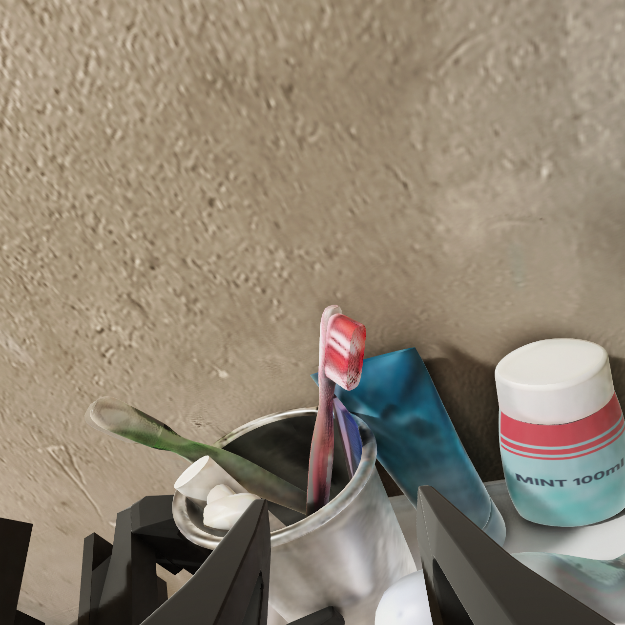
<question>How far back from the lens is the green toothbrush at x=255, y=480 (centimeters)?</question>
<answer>21.0 centimeters.</answer>
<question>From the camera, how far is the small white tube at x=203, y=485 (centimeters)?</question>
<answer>18.9 centimeters.</answer>
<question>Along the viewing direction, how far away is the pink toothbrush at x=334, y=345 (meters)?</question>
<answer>0.162 meters.</answer>
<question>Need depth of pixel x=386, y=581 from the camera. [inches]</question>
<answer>7.7 inches.</answer>
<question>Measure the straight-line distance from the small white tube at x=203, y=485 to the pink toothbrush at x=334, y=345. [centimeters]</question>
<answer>8.4 centimeters.</answer>
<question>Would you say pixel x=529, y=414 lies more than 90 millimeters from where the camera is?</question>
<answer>Yep.</answer>
